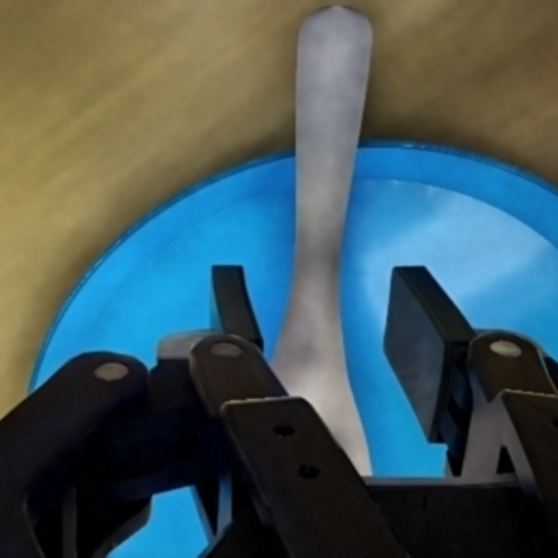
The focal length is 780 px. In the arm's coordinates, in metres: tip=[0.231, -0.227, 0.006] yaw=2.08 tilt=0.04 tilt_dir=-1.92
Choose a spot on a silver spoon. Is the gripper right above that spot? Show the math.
Silver spoon: pixel (318, 154)
Spot straight below the gripper: (301, 274)
Error right in the image ~ 0.002 m
Error up in the image ~ 0.030 m
Image right, in the arm's axes = (cos(yaw), sin(yaw)) = (cos(2.08), sin(2.08)) = (-0.487, 0.873)
Image up, in the arm's axes = (-sin(yaw), cos(yaw)) = (-0.873, -0.487)
Move = error right * image right + error up * image up = 0.002 * (-0.487, 0.873) + 0.030 * (-0.873, -0.487) = (-0.027, -0.013) m
Goal = tip + move = (0.231, -0.227) + (-0.027, -0.013) = (0.204, -0.240) m
Length of the move = sqrt((-0.027)**2 + (-0.013)**2) = 0.030 m
Lined up (within 0.02 m)? 0.030 >= 0.02, so no
